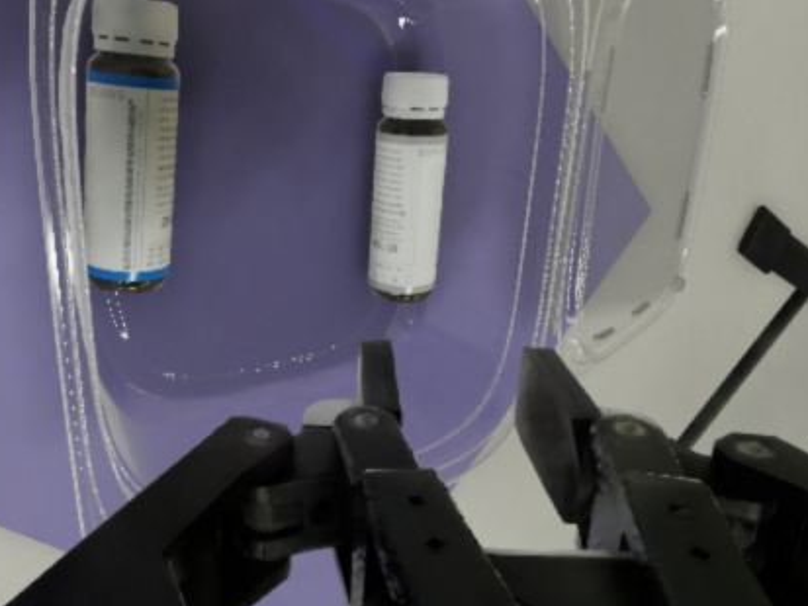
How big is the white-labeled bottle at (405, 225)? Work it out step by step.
Real size ≈ 6.4 cm
Endpoints: (400, 302), (413, 119)
Apparent size = sqrt((413 - 400)^2 + (302 - 119)^2) = 183 px
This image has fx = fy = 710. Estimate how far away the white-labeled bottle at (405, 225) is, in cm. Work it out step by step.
Distance from the camera = focal length * real size / apparent size = 710 * 6.4 / 183 = 24.8 cm
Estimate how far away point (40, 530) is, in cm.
23.6
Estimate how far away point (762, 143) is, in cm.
38.1
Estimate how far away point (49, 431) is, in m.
0.227
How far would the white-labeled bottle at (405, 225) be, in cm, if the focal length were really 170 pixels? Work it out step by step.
Distance from the camera = focal length * real size / apparent size = 170 * 6.4 / 183 = 5.9 cm
